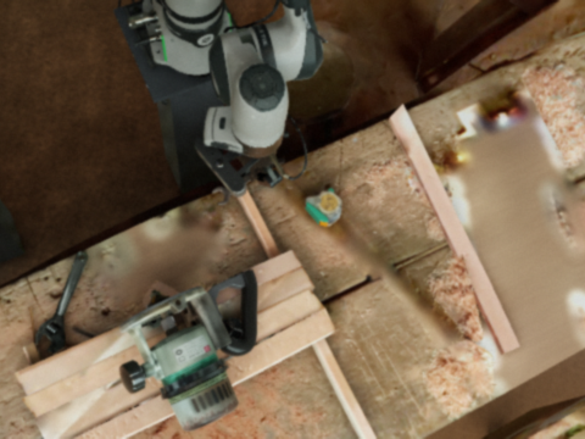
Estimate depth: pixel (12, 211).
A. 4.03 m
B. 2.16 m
B
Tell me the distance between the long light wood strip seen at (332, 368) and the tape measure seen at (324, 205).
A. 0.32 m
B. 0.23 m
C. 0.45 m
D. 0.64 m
A
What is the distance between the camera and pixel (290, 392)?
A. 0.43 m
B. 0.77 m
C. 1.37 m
C
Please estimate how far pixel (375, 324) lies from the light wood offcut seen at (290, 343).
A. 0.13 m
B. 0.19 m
B
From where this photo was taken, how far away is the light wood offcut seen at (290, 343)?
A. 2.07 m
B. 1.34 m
B
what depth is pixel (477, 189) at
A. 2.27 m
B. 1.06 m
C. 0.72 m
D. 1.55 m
D
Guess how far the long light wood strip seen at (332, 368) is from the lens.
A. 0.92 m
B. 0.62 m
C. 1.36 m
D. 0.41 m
C
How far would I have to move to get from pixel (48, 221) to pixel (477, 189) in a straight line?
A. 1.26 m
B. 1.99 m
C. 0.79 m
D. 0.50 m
A
